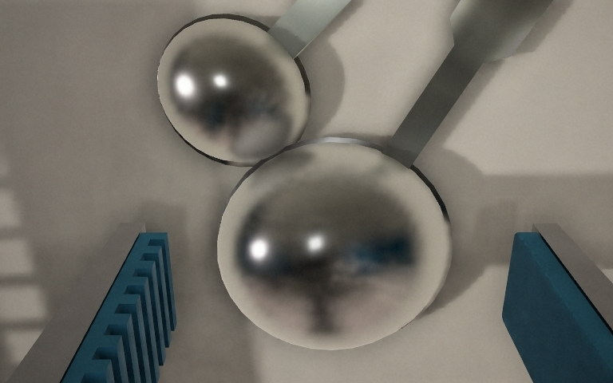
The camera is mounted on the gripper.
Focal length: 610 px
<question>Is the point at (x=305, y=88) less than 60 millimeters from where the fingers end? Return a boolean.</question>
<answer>true</answer>
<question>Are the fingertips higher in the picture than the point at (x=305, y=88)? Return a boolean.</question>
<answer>false</answer>
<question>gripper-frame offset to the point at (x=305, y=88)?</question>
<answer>left 5 millimeters; up 25 millimeters; forward 17 millimeters</answer>
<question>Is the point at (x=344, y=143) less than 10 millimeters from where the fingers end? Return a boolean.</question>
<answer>false</answer>
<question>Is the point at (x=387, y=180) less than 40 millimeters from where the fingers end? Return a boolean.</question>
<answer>true</answer>
